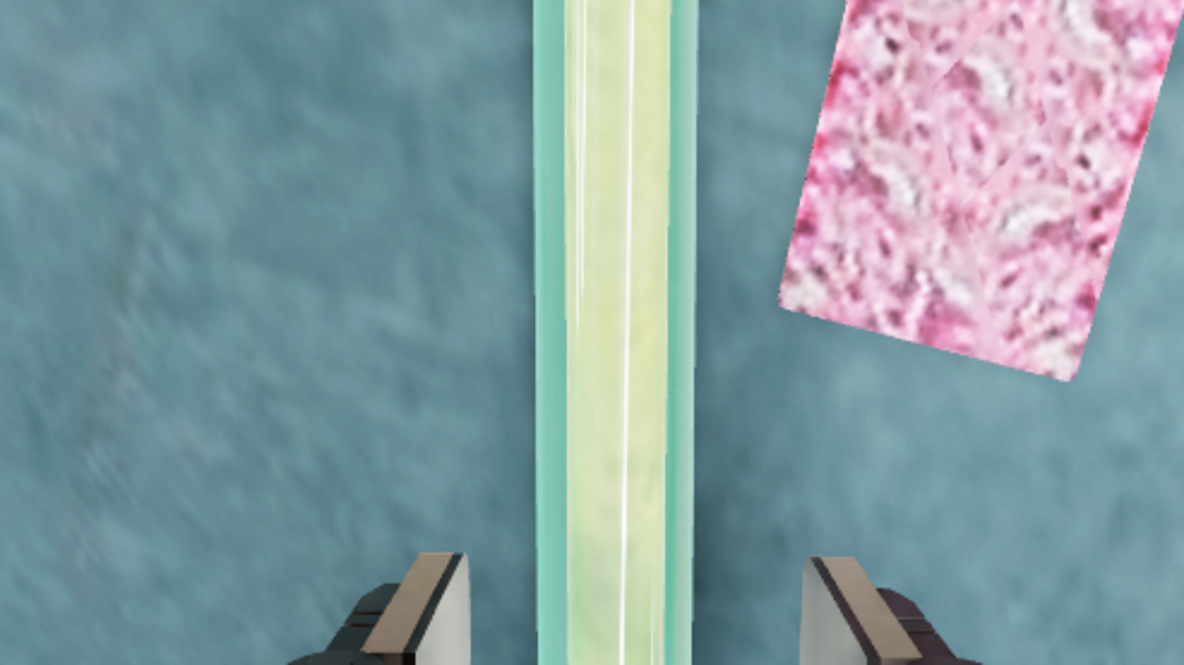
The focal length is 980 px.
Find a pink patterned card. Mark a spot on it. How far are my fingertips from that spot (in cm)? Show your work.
Where the fingertips would meet: at (635, 623), depth ≈ 15.0 cm
Pink patterned card: at (1005, 102), depth ≈ 17.2 cm
Ahead = object depth - fingertip depth = 17.2 - 15.0 = 2.2 cm
Right of the fingertips ≈ 6.6 cm
Down from the fingertips ≈ -8.6 cm
Total distance = √(ahead² + right² + down²) = √(2.2² + 6.6² + (-8.6)²) = 11.1 cm
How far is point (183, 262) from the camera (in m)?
0.18
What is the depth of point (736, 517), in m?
0.19
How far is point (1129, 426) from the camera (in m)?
0.18
